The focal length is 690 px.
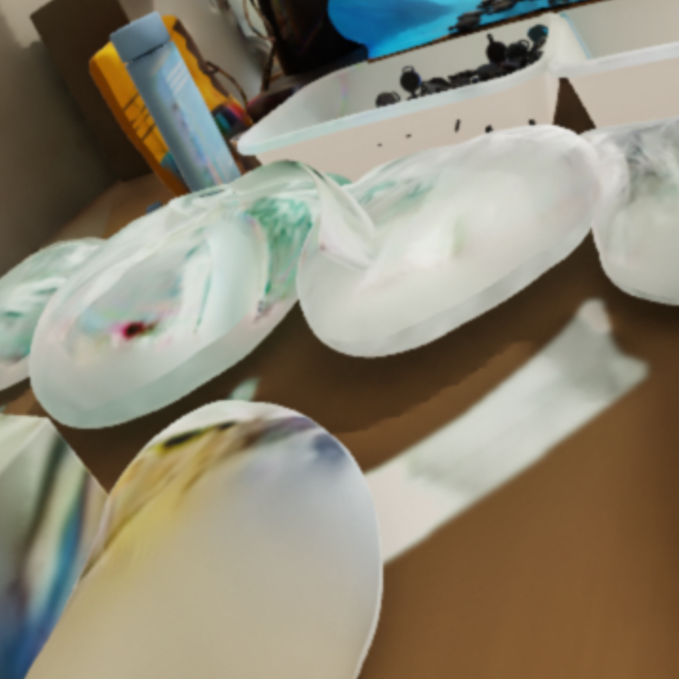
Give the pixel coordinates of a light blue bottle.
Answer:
(209,154)

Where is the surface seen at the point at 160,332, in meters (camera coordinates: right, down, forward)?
(-0.113, -0.004, 0.423)

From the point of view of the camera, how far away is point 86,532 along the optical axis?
33.6 cm

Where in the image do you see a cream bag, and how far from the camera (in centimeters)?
[247, 632], 24.2 centimeters

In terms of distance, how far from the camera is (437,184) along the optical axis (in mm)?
436

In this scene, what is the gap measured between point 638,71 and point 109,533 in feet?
1.672

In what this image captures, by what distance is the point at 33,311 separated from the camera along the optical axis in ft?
1.982

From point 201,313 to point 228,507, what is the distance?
0.540 ft

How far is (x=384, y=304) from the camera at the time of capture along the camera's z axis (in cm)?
37.9

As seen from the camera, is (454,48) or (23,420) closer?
(23,420)

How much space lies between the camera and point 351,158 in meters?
0.638

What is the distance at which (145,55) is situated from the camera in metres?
0.717

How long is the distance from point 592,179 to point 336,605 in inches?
12.15

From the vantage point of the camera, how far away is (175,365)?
0.427 m

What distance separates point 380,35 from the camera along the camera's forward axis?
2.615 ft

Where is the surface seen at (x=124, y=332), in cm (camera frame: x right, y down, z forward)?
(-13.7, -0.4, 42.5)

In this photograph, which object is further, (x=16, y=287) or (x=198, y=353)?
(x=16, y=287)

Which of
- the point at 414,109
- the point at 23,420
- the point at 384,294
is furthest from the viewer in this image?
the point at 414,109

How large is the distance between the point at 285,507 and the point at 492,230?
7.72 inches
